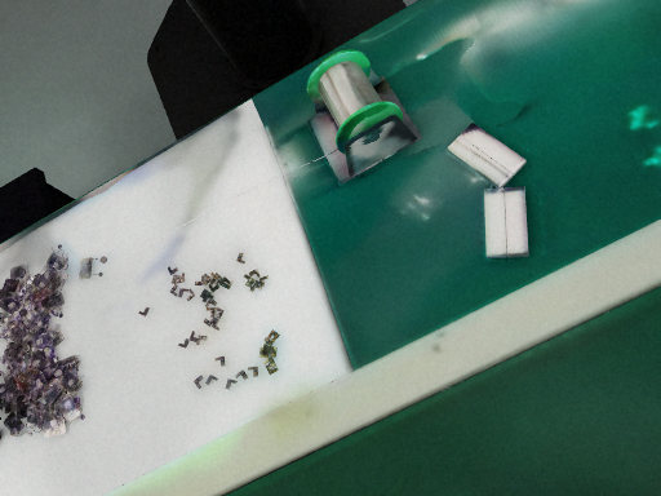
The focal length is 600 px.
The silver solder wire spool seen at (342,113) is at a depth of 22 inches.
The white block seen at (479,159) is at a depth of 22 inches.
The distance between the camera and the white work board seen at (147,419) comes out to 23 inches.
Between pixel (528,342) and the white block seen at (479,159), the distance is 7 inches.
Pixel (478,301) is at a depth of 21 inches.
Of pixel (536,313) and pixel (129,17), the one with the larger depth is pixel (129,17).
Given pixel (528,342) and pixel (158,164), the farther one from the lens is pixel (158,164).
